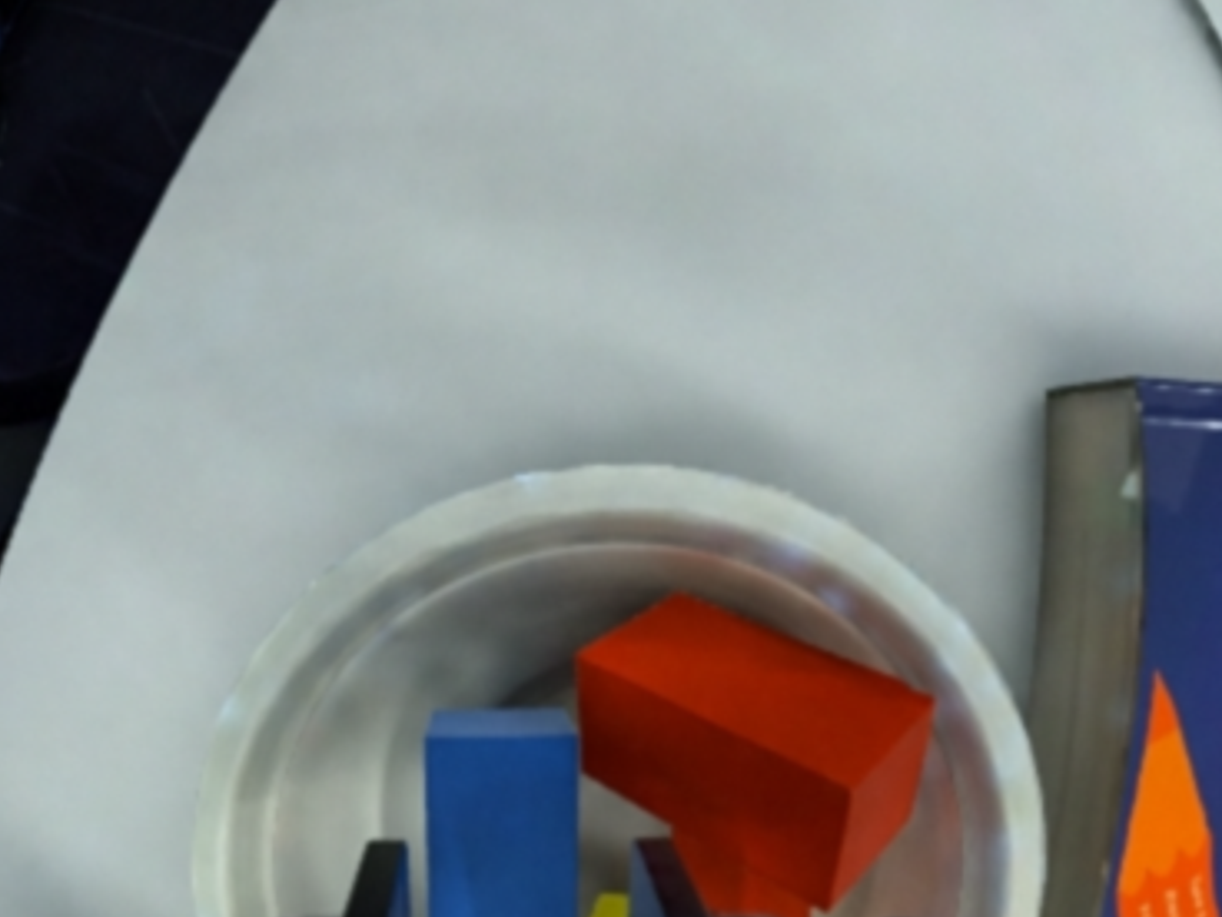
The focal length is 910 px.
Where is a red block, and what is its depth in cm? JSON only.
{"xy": [695, 719], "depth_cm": 14.6}
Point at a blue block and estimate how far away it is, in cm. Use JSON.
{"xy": [509, 835], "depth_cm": 16.7}
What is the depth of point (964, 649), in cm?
13.1
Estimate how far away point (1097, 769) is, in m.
0.149
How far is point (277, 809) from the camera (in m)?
0.162
